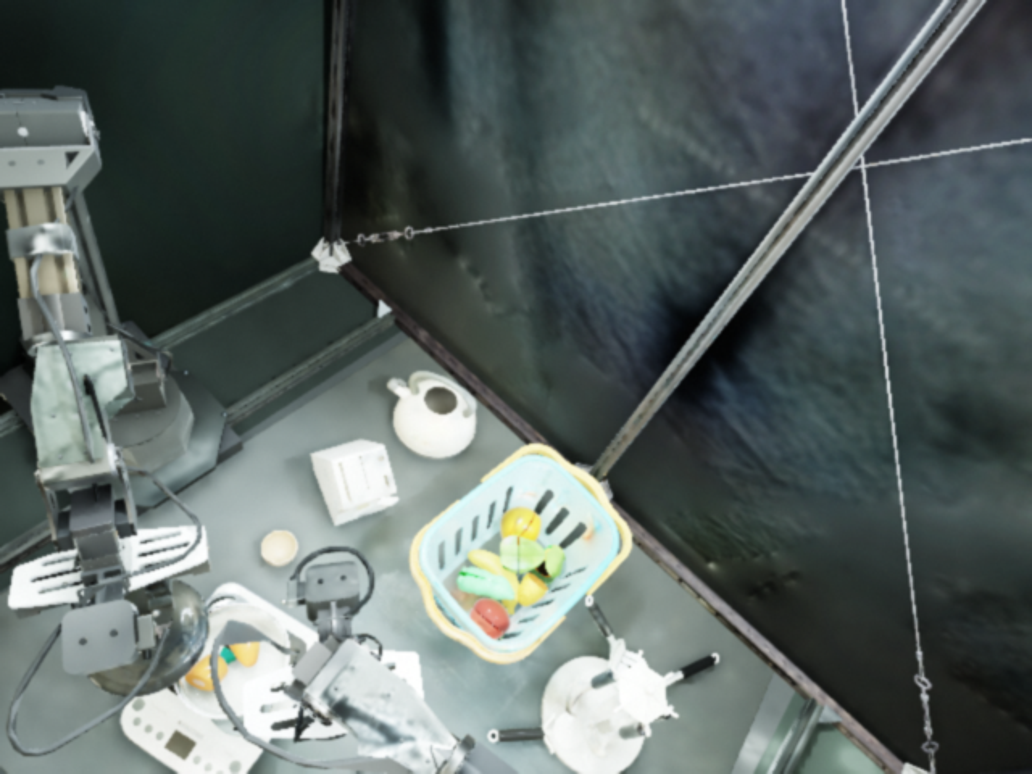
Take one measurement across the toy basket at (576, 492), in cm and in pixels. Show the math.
Physical size ≈ 18.7 cm
Edge pixels: (462, 498), (570, 609)
Size in pixels = √((570 − 462)² + (609 − 498)²) = 155 px
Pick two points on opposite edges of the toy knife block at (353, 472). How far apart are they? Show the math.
Physical size ≈ 10.4 cm
Edge pixels: (344, 443), (367, 514)
Size in pixels = √((367 − 344)² + (514 − 443)²) = 75 px
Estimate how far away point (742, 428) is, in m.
0.778
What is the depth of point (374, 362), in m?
1.071
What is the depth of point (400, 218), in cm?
99.7
